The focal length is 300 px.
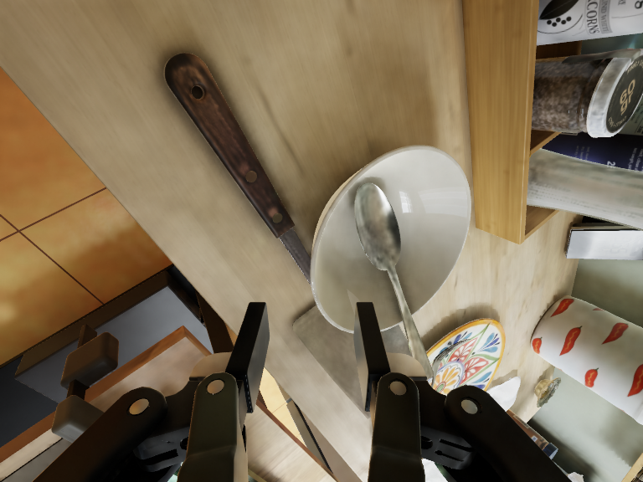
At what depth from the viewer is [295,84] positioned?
0.610 feet

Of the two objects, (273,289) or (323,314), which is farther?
(273,289)

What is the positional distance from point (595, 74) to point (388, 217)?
163 mm

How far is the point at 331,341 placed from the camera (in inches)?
10.53

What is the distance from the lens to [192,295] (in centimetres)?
106.7

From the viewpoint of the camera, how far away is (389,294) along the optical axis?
0.858ft

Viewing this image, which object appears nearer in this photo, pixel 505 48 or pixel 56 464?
pixel 56 464

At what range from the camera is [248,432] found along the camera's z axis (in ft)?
1.290

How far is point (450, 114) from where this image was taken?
0.258 meters

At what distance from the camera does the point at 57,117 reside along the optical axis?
13.9 cm

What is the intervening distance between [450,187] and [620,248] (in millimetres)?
421

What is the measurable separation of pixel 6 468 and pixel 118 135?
317 millimetres

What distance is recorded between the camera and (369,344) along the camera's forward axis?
10.5 cm

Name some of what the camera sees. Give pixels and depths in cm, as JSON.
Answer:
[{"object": "spoon", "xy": [370, 220], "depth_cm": 23.1}, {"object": "spatula", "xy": [185, 70], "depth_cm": 14.6}, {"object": "white cylinder", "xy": [577, 345], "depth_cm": 51.7}]

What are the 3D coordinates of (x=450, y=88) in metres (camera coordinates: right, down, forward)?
(0.106, -0.126, 0.248)

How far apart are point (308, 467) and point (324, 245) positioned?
18.01 inches

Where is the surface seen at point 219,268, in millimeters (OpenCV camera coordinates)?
(-70, 19, 208)

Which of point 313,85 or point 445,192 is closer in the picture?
point 313,85
